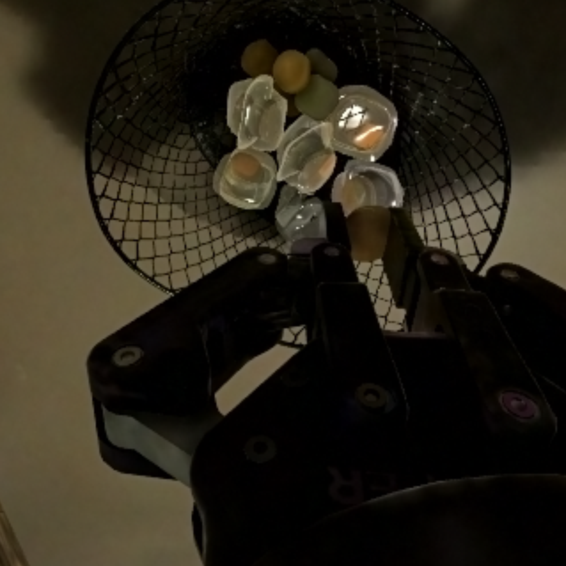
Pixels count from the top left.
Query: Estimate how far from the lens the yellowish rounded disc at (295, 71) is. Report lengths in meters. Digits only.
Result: 0.267
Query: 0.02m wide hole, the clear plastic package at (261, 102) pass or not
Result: Nope
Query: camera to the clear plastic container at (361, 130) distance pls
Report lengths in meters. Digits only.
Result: 0.265
